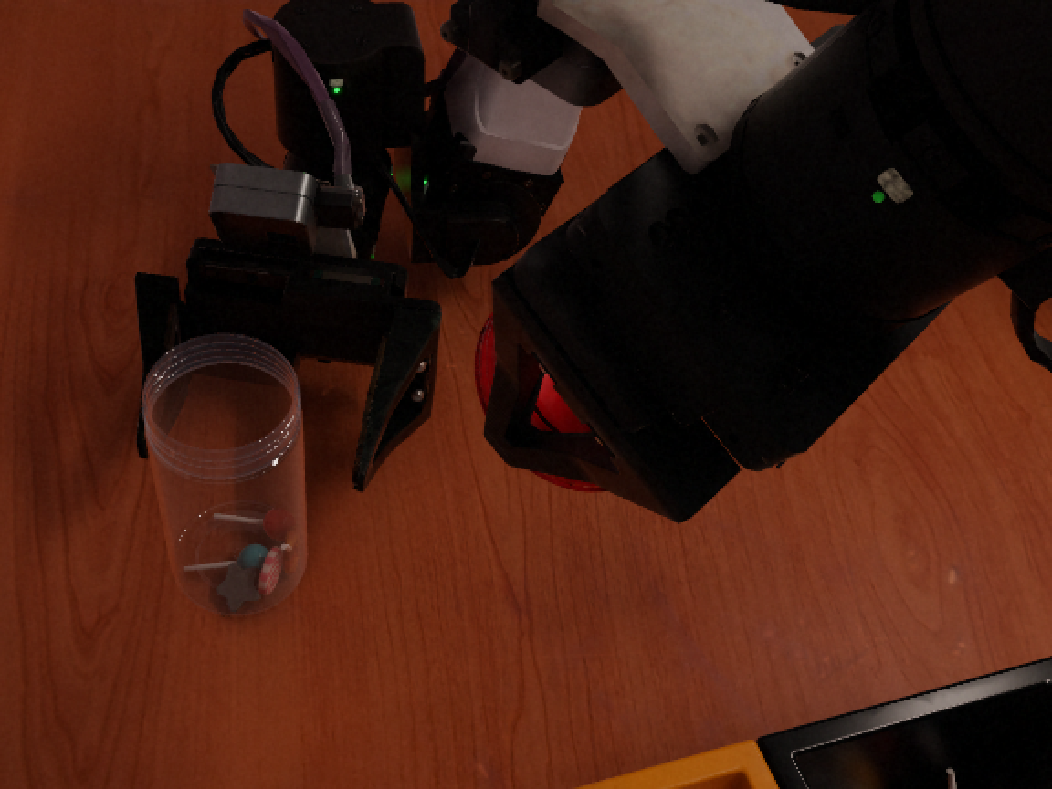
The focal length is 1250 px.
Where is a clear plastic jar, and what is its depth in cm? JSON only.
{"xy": [229, 515], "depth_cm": 49.0}
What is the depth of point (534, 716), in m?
0.524
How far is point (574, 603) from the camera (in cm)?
55.9
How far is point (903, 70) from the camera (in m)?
0.215
